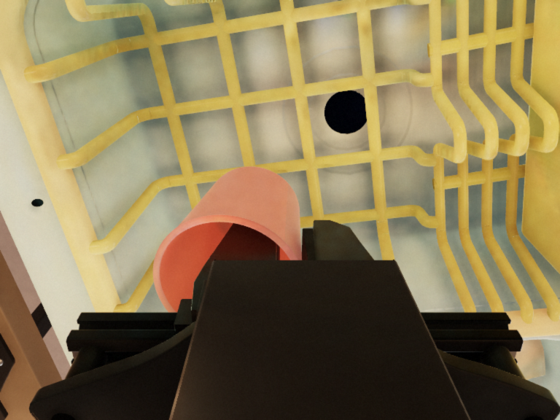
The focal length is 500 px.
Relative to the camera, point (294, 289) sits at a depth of 69 mm.
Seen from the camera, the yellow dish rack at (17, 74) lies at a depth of 135 mm.
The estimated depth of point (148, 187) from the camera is 195 mm.
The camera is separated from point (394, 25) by 177 mm.
